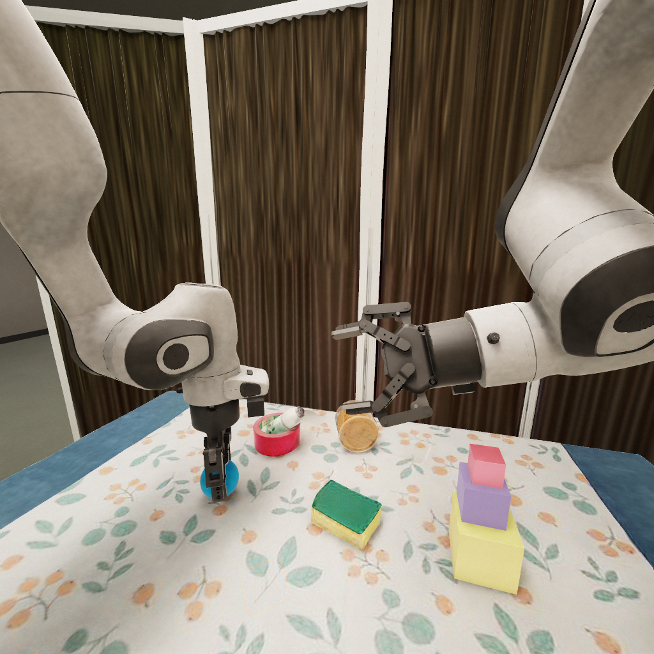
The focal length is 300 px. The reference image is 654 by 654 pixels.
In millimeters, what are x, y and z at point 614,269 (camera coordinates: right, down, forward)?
(202, -40, 214)

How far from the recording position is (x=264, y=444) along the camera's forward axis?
2.031ft

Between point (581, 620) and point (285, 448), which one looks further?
point (285, 448)

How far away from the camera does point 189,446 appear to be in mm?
659

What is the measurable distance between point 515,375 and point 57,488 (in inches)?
29.80

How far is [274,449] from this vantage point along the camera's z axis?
61.7cm

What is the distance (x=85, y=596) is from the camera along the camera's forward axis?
36.8 centimetres

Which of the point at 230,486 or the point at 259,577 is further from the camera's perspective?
the point at 230,486

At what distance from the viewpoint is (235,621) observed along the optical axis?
343 mm

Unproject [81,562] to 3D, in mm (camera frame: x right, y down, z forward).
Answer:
(-331, 318, 410)

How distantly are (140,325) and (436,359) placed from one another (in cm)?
33.6

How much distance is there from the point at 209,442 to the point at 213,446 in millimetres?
17

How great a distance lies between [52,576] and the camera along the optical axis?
0.393m

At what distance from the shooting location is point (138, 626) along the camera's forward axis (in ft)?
1.107

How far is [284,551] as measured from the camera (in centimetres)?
42.3

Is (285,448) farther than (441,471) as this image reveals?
Yes

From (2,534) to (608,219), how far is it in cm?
83.2
